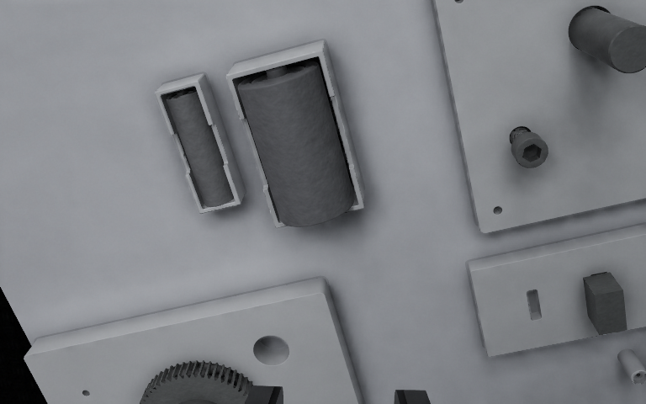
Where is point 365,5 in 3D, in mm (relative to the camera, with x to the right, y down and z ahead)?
(17, -77, 256)

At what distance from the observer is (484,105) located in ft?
0.856

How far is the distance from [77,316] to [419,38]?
20.8 centimetres

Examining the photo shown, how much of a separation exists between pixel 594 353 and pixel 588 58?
14.7cm

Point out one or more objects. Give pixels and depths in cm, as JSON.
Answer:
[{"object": "grey block", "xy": [606, 305], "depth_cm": 27.6}, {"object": "dark grey fastener", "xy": [523, 147], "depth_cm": 24.7}, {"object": "thick grey cylinder", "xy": [281, 139], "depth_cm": 24.5}]

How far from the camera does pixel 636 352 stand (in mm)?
315

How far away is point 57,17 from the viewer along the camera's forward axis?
0.262m

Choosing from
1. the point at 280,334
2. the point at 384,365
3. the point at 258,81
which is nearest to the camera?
the point at 258,81

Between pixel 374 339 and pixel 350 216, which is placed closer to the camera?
pixel 350 216

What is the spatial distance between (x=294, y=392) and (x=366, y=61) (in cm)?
16.0

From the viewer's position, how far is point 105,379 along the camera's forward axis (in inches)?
12.44

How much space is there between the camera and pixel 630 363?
30.5 cm

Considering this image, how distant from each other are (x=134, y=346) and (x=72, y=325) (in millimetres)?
37

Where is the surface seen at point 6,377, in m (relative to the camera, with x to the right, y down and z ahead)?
(-0.166, 0.092, 0.343)

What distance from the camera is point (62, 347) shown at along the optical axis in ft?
1.017

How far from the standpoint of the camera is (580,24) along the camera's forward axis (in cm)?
23.9

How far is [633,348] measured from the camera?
314mm

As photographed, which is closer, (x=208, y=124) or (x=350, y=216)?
(x=208, y=124)
